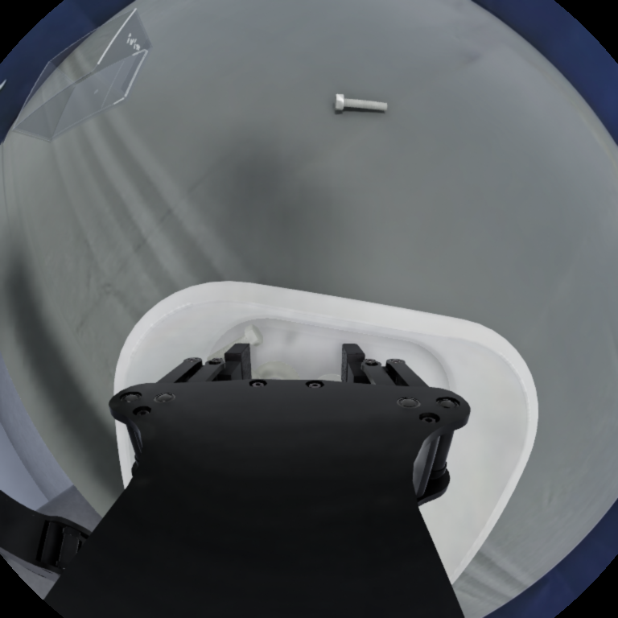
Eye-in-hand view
Please estimate how far the bolt @ (356, 104) lies from the clear small plastic box @ (110, 88). [cm] Roughly is fine.
=> 19
Estimate the distance from the camera to the surface at (162, 358). [cm] Roughly is fine.
=> 10
In this picture, how far from the camera is the clear small plastic box @ (110, 88), in cm? Roughly is fine.
=> 12
How much distance separates the camera from the surface at (323, 360), in cm? Roughly is fine.
=> 14
Relative to the camera, is the surface at (224, 367) nearer than the bolt @ (356, 104)?
=> yep
Roughly how far is the surface at (274, 404) from the surface at (495, 491) in the actual scene, in cm? Roughly is fine.
=> 10
Along the viewing direction, how far away is the surface at (242, 348), in cm? Roughly is fine.
=> 12
